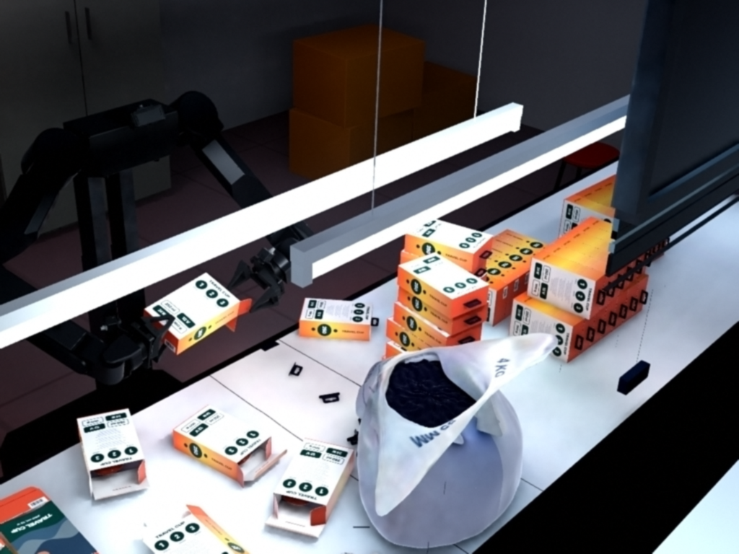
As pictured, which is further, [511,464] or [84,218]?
[84,218]

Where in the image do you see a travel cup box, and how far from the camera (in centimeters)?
[512, 278], 277.2 centimeters

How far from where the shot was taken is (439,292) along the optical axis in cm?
226.6

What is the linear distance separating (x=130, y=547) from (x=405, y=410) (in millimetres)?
616

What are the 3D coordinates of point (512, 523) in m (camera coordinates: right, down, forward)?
(0.307, 0.528, 2.127)

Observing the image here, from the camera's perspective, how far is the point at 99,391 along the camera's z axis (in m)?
2.891

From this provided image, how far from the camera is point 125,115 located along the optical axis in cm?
244.3

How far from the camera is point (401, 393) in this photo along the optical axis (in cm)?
208.4

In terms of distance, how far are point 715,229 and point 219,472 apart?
1.990 meters

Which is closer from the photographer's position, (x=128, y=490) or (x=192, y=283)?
(x=128, y=490)

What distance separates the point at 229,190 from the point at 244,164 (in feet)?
0.263

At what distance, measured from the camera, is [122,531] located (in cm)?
202.9

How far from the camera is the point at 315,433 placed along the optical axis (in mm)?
2326

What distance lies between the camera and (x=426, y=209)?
5.235 feet

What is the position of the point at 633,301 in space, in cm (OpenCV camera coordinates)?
(74.4, 7.0, 280.3)

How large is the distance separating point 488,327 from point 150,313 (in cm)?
97.7

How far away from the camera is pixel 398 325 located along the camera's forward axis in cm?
244.4

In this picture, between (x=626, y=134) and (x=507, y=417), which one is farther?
(x=507, y=417)
